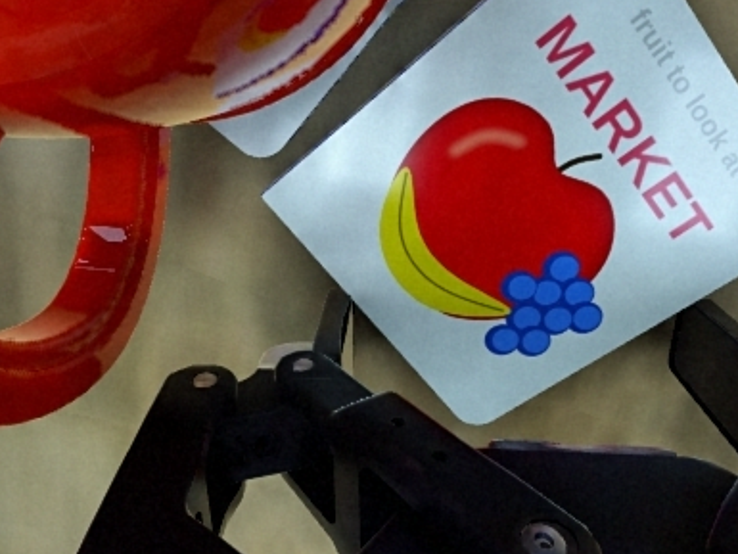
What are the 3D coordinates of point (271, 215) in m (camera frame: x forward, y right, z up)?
(0.154, -0.027, 0.018)

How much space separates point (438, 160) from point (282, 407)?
66 millimetres

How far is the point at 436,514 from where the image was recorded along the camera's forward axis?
0.076 meters

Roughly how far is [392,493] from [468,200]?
0.069m

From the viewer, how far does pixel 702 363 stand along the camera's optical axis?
0.141 metres

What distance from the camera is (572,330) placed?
0.481 ft

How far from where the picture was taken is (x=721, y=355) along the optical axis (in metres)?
0.132

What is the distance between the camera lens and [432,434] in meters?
0.087

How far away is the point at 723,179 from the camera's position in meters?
0.129

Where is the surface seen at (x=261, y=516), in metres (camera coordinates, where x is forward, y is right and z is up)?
(0.197, -0.037, -0.082)

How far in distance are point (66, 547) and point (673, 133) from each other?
0.237 m

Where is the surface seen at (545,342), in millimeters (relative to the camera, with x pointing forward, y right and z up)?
(148, 46, -16)

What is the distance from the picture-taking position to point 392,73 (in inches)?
5.42

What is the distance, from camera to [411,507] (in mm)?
83

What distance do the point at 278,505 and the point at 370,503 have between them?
0.111m

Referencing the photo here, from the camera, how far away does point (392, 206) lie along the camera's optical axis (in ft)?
0.447
